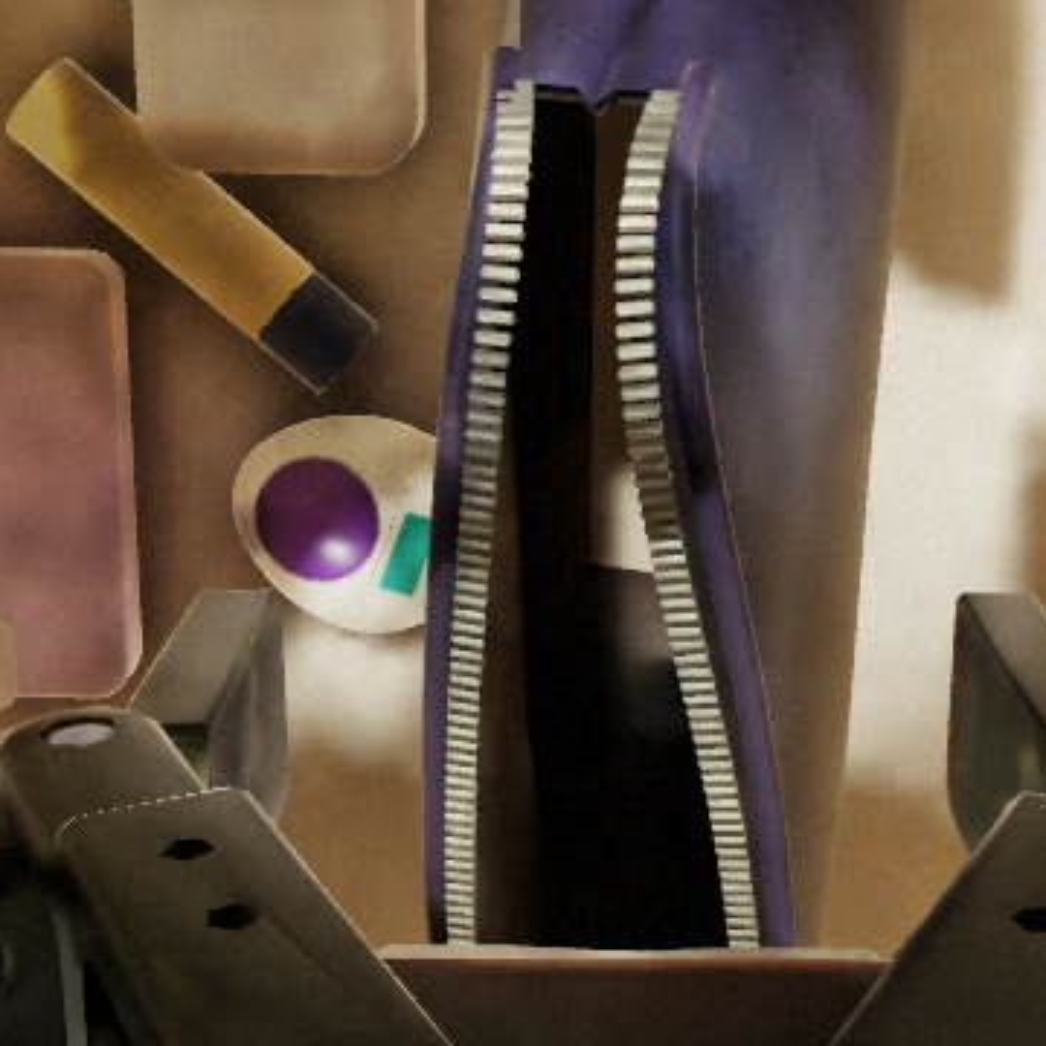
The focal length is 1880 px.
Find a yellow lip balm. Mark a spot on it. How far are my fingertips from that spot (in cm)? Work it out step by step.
Where the fingertips would meet: at (619, 669), depth ≈ 18.4 cm
Yellow lip balm: at (138, 193), depth ≈ 30.8 cm
Ahead = object depth − fingertip depth = 30.8 − 18.4 = 12.4 cm
Right of the fingertips ≈ -7.7 cm
Down from the fingertips ≈ -6.8 cm
Total distance = √(ahead² + right² + down²) = √(12.4² + (-7.7)² + (-6.8)²) = 16.1 cm
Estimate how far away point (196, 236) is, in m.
0.31
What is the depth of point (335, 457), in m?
0.32
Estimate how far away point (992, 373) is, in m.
0.33
